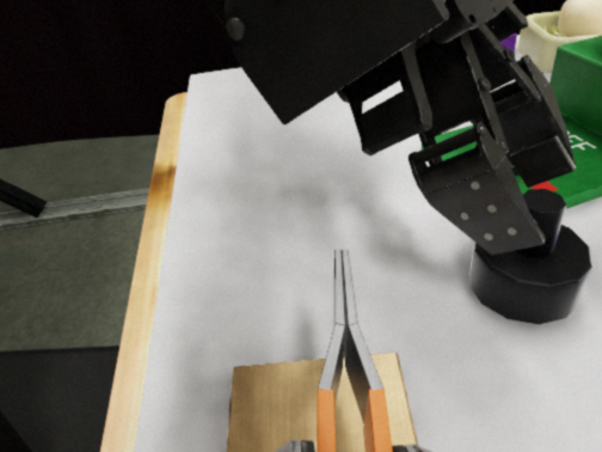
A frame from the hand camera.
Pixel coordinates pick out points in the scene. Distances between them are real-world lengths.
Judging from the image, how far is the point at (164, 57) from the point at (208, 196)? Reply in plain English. About 135.7 centimetres apart.
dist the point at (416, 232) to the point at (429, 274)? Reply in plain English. roughly 3.9 centimetres
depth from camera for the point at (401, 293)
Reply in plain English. Around 29.8 centimetres.
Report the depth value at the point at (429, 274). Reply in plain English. I'd say 30.8 centimetres.
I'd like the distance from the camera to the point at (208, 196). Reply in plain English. Roughly 39.1 centimetres from the viewpoint.
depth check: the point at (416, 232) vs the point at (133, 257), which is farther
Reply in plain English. The more distant is the point at (133, 257).
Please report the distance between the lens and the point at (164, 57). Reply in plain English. Estimated at 160.4 centimetres.
